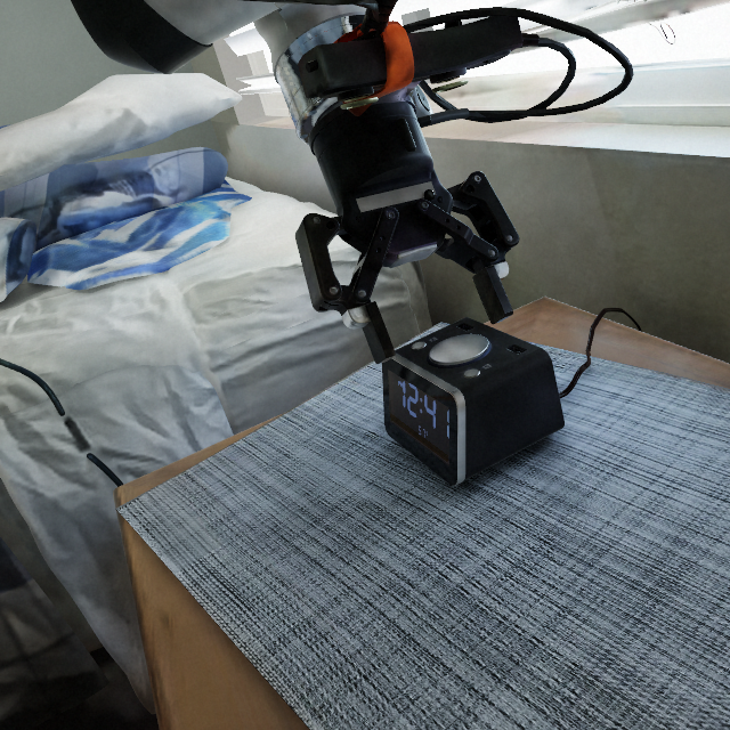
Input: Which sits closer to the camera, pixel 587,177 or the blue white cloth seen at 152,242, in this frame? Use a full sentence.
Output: In the depth comparison of pixel 587,177 and the blue white cloth seen at 152,242, the closer one is pixel 587,177.
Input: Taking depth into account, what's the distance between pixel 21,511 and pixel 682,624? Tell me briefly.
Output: The straight-line distance between pixel 21,511 and pixel 682,624 is 0.647 meters.
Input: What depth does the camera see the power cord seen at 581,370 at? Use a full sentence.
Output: The power cord seen at 581,370 sits 0.524 meters from the camera.
